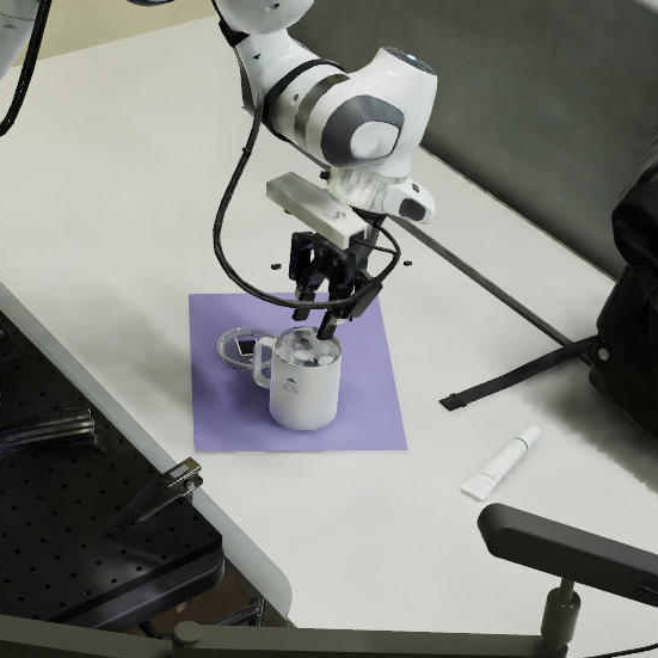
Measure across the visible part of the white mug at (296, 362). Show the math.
Physical size ≈ 12.7 cm
Opposite edges: (293, 428), (298, 326)
Apparent size = √((298 - 293)² + (428 - 326)²) = 102 px
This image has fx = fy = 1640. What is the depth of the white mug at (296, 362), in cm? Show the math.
Distance = focal length · physical size / apparent size = 1640 · 12.7 / 102 = 204.2 cm
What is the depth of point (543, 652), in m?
1.369
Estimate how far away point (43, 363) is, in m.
1.929
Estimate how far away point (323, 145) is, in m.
1.783
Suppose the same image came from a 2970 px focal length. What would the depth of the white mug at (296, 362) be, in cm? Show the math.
Distance = focal length · physical size / apparent size = 2970 · 12.7 / 102 = 369.8 cm
